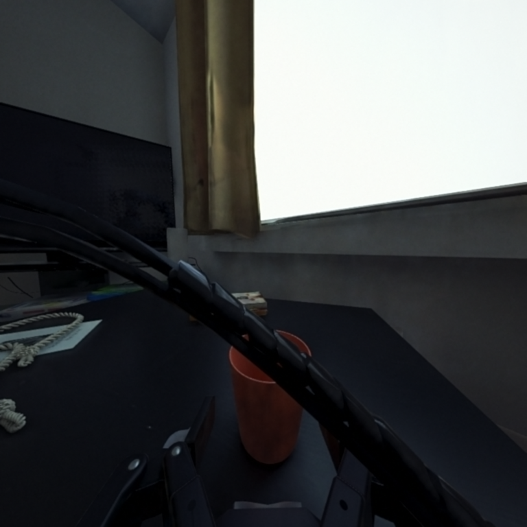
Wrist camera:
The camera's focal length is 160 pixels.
Relative to my fingers, the white rope at <27, 351> is on my left.
Relative to my fingers, the surface at <22, 445> is on my left.
Relative to my fingers, the white printed card at <66, 338> is on my left.
Relative to my fingers, the surface at <305, 434> is on my right.
Relative to my fingers, the surface at <386, 412> is on my right.
On the wrist cam picture, the surface at <305, 434> is away from where the fingers aim, vertically, by 4.8 centimetres down.
The forward distance from the fingertips along the approach axis to the white printed card at <66, 338> is 17.3 centimetres.
The distance between the lens and the white rope at <27, 351> is 25.0 centimetres.
